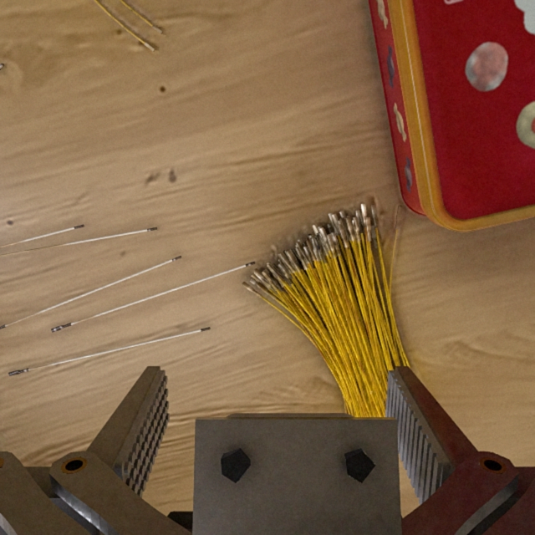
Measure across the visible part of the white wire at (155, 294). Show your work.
True span ≈ 13.3 cm
Endpoints: (51, 330), (254, 262)
Span in the image = √((254 − 51)² + (330 − 262)²) = 214 px
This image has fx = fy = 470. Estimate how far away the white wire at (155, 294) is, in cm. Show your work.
Distance from the camera = focal length × true span ÷ span in the image = 470 × 13.3 ÷ 214 = 29.2 cm
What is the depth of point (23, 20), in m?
0.25
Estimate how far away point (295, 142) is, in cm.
26.1
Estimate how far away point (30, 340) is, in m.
0.30
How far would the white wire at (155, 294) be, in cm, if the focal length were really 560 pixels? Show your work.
Distance from the camera = focal length × true span ÷ span in the image = 560 × 13.3 ÷ 214 = 34.8 cm
